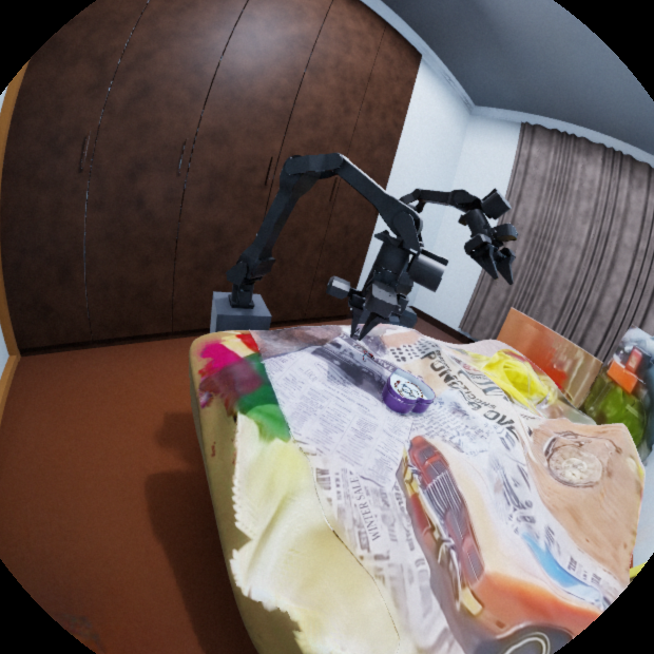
Q1. Report the point-to-point distance between the purple heart-shaped box located at (x=397, y=406) and the spot at (x=141, y=80). (in cm) Return JSON.
A1. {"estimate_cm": 156.8}

Q2. Estimate how far from the lens the purple heart-shaped box located at (x=397, y=406) is. (in cm) Return JSON.
A2. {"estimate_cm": 47.0}

Q3. Please estimate how far the spot at (x=185, y=436) lies from the spot at (x=85, y=419). (in cm) Return JSON.
A3. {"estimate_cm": 45.0}

Q4. For my depth test, please say which of the spot at (x=85, y=419) and the spot at (x=233, y=227) is the farther object. Return JSON.
A4. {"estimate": "spot at (x=233, y=227)"}

Q5. In terms of depth, which comes first from the camera: the spot at (x=334, y=121) or the spot at (x=185, y=436)? Return JSON.
A5. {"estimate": "spot at (x=185, y=436)"}

